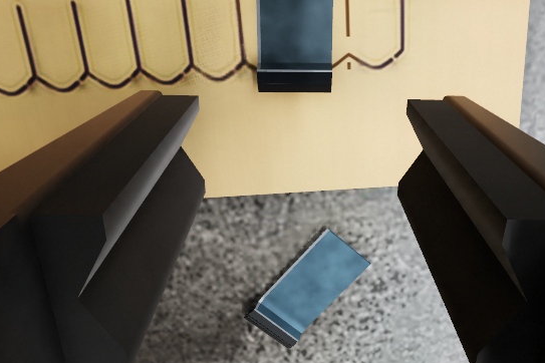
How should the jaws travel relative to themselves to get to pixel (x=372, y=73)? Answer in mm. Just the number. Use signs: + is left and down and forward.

(-23, -4, +61)

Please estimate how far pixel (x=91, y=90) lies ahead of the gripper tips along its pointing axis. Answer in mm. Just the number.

61

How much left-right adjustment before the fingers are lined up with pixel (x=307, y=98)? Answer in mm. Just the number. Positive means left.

-2

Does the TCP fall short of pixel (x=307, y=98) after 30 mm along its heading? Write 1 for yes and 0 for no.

1

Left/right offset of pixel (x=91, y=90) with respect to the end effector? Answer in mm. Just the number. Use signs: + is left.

+69

